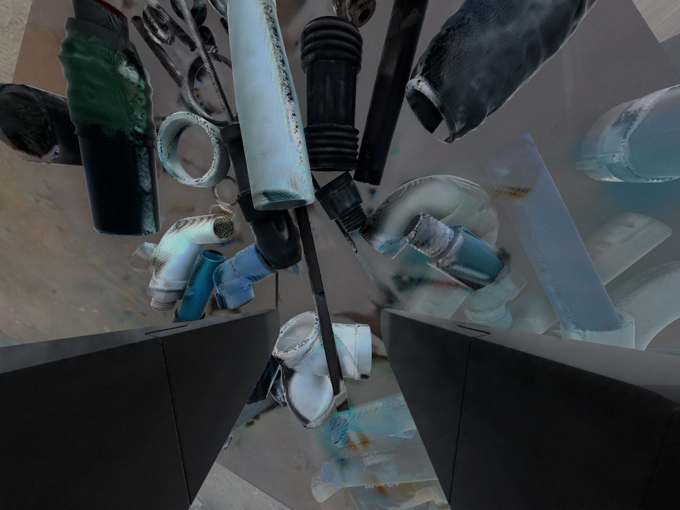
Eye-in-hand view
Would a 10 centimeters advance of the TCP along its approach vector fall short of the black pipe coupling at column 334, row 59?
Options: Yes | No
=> No
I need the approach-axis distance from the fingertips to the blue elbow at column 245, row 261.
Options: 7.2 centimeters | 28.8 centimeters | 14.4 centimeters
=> 7.2 centimeters
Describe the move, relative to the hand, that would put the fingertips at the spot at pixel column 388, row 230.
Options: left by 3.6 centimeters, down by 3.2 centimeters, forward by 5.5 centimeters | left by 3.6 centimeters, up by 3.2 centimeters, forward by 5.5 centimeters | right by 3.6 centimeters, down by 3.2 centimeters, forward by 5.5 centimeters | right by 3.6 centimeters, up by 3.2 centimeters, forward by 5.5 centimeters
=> right by 3.6 centimeters, up by 3.2 centimeters, forward by 5.5 centimeters
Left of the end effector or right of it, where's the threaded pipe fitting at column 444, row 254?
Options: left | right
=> right
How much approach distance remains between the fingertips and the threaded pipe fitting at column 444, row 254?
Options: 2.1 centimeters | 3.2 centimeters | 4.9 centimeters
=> 3.2 centimeters
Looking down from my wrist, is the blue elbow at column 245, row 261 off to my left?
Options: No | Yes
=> Yes
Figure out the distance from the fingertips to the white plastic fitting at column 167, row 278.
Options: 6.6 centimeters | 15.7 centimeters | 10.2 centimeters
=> 15.7 centimeters
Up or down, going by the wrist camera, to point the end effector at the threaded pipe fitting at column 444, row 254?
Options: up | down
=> up
